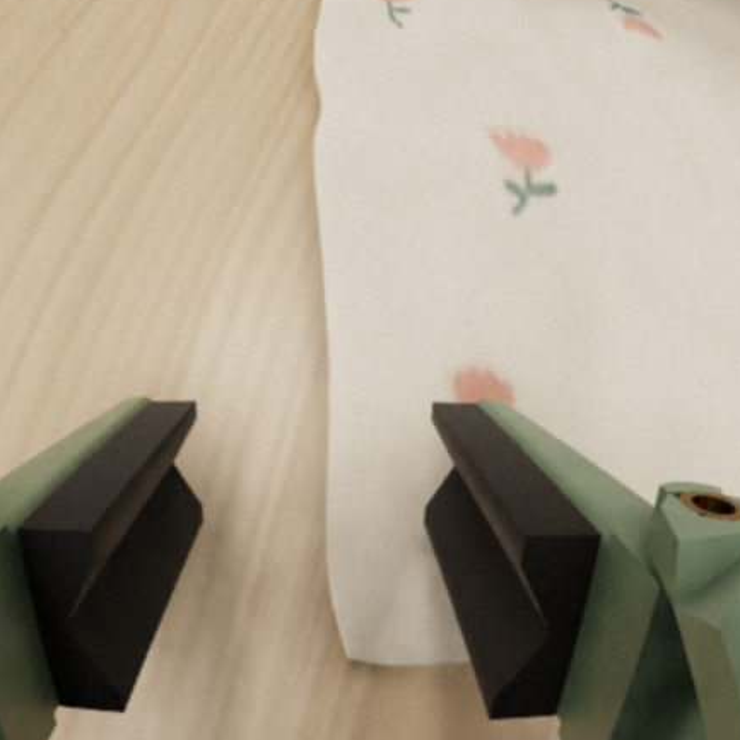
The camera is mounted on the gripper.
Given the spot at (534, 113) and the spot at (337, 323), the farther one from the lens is the spot at (534, 113).
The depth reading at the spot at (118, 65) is one hundred sixty-nine millimetres.
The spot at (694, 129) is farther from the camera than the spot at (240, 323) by forty millimetres.
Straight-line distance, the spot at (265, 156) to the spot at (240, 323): fifty-one millimetres.
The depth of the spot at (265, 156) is one hundred fifty-four millimetres.
